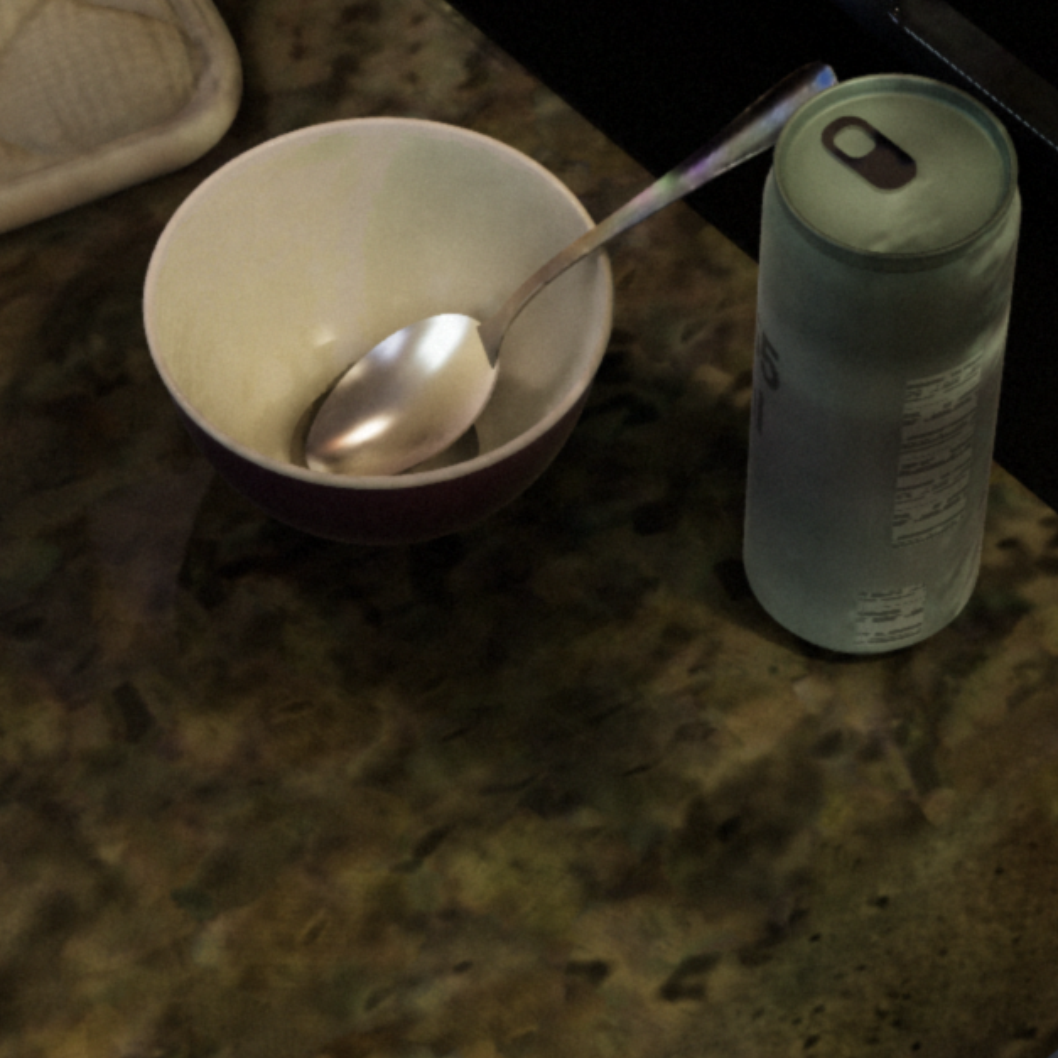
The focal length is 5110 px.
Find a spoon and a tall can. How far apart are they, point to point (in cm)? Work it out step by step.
Spoon: pixel (421, 361), depth ≈ 127.3 cm
Tall can: pixel (847, 387), depth ≈ 115.0 cm
Gap across the image ≈ 9.2 cm
Depth gap = 127.3 - 115.0 = 12.3 cm
Straight-line distance = sqrt(gap across the image^2 + depth gap^2) = sqrt(9.2^2 + 12.3^2) = 15.4 cm
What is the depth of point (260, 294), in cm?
128.0
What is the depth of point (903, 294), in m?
1.122
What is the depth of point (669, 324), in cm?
130.3
